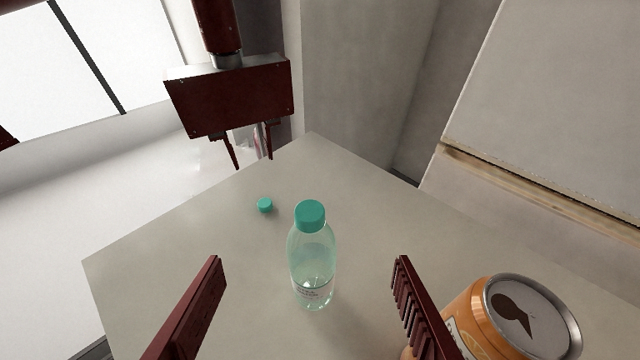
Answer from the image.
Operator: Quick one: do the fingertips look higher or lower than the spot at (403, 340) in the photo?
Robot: Higher
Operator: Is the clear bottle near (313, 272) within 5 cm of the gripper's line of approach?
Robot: No
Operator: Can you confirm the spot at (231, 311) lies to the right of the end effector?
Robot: No
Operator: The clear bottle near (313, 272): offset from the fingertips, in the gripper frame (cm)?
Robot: Left: 0.1 cm, then down: 10.9 cm, then forward: 10.3 cm
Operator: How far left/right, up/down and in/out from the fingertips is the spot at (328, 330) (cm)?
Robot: Right: 1.9 cm, then down: 25.5 cm, then forward: 12.9 cm
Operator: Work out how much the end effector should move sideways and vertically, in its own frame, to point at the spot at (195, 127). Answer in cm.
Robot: Left: 16.7 cm, then up: 3.0 cm
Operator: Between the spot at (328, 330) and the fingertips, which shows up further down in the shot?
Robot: The spot at (328, 330)
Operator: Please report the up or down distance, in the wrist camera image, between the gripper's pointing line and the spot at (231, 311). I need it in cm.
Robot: Down: 24.6 cm
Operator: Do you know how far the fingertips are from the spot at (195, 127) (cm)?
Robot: 28.6 cm
